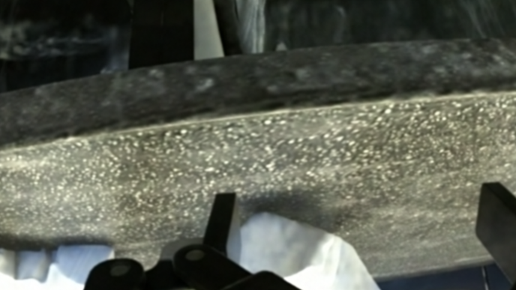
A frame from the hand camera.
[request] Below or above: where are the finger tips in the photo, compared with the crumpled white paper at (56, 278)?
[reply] In the photo, the finger tips are above the crumpled white paper at (56, 278).
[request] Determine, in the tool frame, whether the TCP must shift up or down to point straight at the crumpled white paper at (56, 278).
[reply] For pointing at the crumpled white paper at (56, 278), the required vertical shift in the gripper frame is down.
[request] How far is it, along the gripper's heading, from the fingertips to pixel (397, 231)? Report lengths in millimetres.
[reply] About 238 mm along the axis.
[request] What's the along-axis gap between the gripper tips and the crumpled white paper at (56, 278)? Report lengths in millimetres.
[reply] The crumpled white paper at (56, 278) is 125 mm ahead.
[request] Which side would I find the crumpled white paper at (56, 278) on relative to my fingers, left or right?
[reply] left
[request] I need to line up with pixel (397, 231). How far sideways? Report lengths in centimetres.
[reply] About 8.7 cm to the right.
